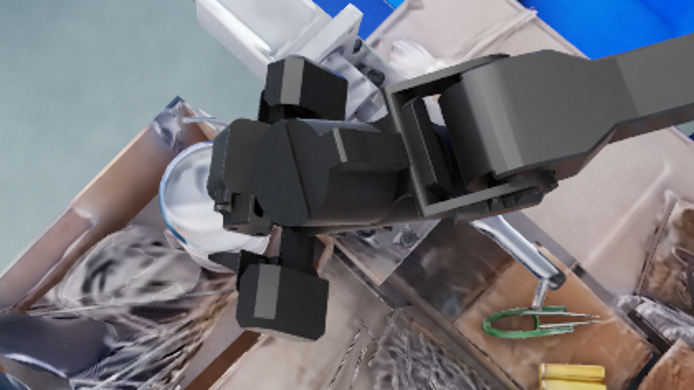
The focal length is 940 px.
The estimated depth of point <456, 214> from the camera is 19.9 inches.
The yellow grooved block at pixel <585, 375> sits 30.6 inches from the camera.
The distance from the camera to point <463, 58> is 34.9 inches.
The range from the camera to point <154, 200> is 30.8 inches.
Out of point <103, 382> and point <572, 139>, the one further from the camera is point <103, 382>.
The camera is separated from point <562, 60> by 20.0 inches.
